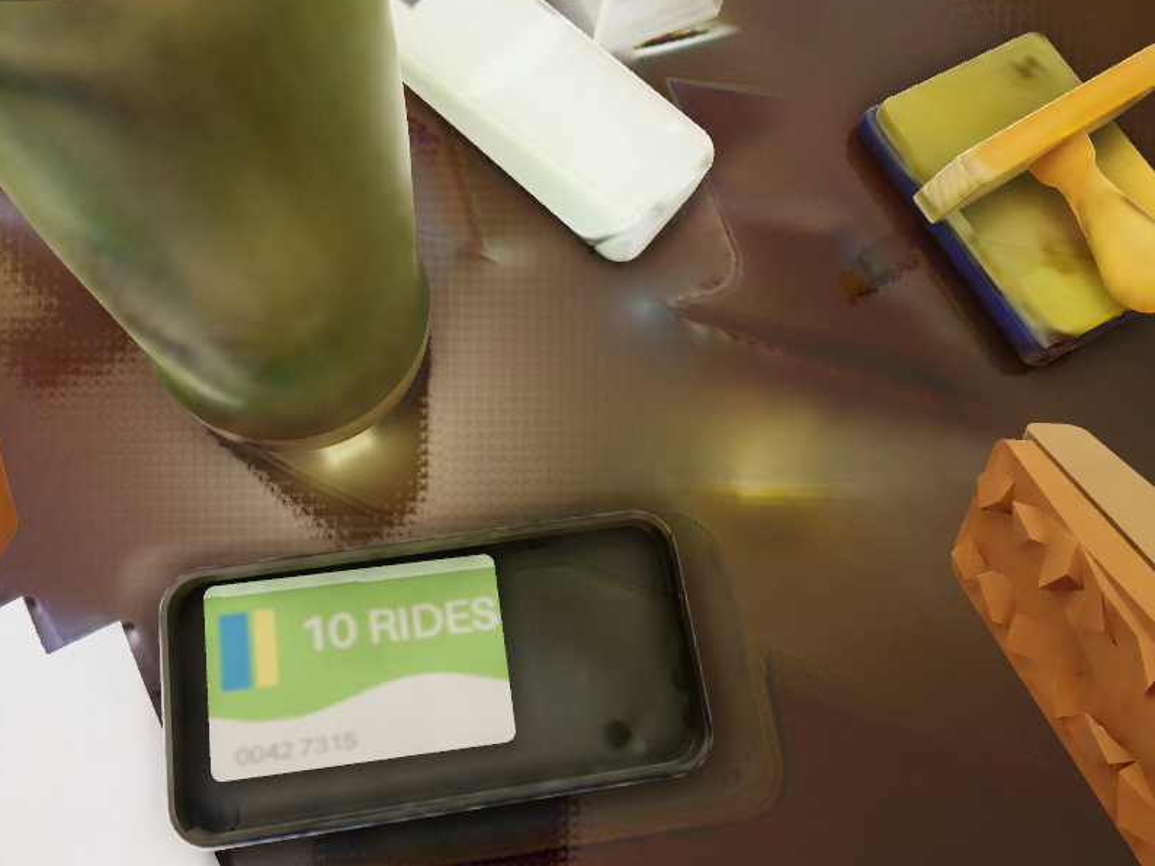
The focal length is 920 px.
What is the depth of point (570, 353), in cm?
29.4
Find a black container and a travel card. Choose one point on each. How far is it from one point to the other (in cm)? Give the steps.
Black container: pixel (593, 606), depth ≈ 26.9 cm
Travel card: pixel (310, 676), depth ≈ 25.6 cm
Difference across the image ≈ 8.2 cm
Depth difference = 26.9 − 25.6 = 1.3 cm
Straight-line distance = √(difference across the image² + depth difference²) = √(8.2² + 1.3²) = 8.3 cm
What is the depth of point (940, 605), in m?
0.275
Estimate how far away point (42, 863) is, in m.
0.245
